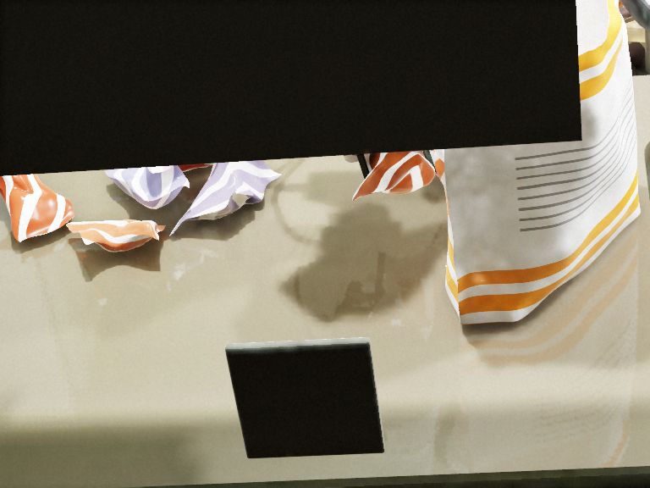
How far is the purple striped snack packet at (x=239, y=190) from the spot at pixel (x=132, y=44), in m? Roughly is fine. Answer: 0.7 m
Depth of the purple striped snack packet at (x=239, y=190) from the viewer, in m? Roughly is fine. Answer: 1.9 m
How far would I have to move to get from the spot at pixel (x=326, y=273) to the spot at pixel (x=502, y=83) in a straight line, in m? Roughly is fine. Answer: 0.6 m
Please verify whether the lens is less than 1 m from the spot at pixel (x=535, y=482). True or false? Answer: false
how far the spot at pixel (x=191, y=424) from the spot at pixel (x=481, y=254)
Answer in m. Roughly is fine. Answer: 0.3 m
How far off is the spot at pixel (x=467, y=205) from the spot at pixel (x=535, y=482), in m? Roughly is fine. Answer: 0.3 m
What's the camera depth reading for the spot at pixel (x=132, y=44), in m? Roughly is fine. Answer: 1.2 m
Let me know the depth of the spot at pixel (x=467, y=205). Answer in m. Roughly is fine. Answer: 1.7 m
